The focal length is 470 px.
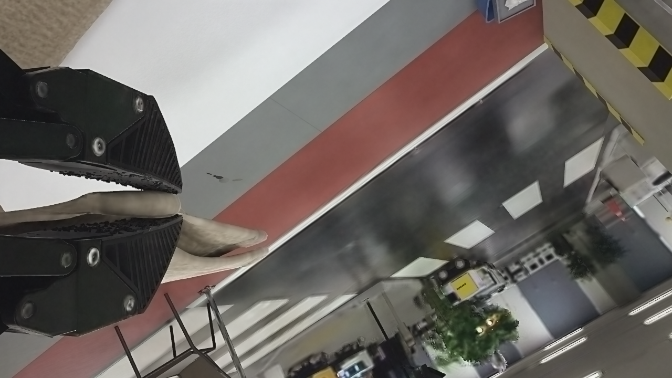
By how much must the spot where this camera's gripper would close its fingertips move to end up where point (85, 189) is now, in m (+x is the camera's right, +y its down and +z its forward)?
(-0.229, -0.006, 0.364)

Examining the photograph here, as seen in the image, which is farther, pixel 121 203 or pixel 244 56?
pixel 244 56

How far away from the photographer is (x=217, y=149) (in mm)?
2047

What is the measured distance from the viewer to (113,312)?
13.7 centimetres

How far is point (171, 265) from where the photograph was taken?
8.58 inches

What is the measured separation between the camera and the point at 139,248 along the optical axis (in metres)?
0.151

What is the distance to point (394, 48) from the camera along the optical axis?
2.068 m

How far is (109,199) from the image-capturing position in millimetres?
167

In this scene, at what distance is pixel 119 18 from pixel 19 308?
363 millimetres

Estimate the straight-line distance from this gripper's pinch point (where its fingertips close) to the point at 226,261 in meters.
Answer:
0.056

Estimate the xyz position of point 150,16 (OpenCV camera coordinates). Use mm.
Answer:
(-162, -151, 412)

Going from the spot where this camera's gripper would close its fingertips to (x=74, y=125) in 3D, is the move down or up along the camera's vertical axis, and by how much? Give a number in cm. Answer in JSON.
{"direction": "up", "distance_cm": 2.2}

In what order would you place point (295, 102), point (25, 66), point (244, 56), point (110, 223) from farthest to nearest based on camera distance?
point (295, 102) > point (244, 56) > point (25, 66) > point (110, 223)

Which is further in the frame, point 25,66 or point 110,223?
point 25,66

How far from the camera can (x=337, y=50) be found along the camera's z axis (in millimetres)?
1888

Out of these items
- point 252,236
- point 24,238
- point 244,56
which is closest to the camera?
point 24,238

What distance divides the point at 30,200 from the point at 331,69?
155.9 centimetres

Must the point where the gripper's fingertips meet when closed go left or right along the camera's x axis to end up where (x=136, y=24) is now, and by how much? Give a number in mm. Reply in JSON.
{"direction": "left", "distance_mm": 104}

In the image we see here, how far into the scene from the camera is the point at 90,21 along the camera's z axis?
380 mm

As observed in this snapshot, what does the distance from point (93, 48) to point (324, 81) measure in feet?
5.411

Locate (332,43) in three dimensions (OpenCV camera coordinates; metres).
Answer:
(-0.005, -0.173, 0.561)

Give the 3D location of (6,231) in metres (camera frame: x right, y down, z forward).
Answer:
(-0.114, 0.015, 0.162)

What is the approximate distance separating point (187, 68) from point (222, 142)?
1.576 m

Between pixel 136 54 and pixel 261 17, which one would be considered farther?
pixel 261 17

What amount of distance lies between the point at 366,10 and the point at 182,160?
0.973 feet

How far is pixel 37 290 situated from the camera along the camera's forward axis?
0.107m

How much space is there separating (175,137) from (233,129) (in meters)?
1.454
